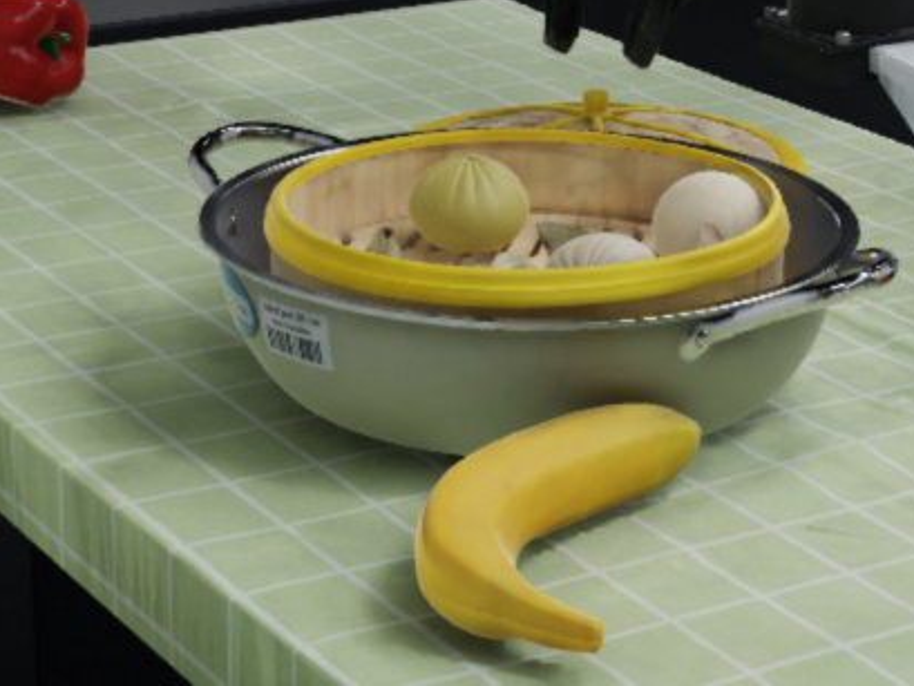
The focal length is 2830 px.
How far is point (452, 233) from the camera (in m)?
1.22
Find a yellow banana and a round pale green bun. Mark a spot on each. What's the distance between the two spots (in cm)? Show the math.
Yellow banana: pixel (591, 481), depth ≈ 105.0 cm
Round pale green bun: pixel (486, 191), depth ≈ 122.3 cm
Offset across the image ≈ 12.3 cm
Depth offset = 122.3 - 105.0 = 17.3 cm
Total distance = √(offset across the image² + depth offset²) = √(12.3² + 17.3²) = 21.2 cm
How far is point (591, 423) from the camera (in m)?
1.06
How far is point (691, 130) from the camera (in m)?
1.49
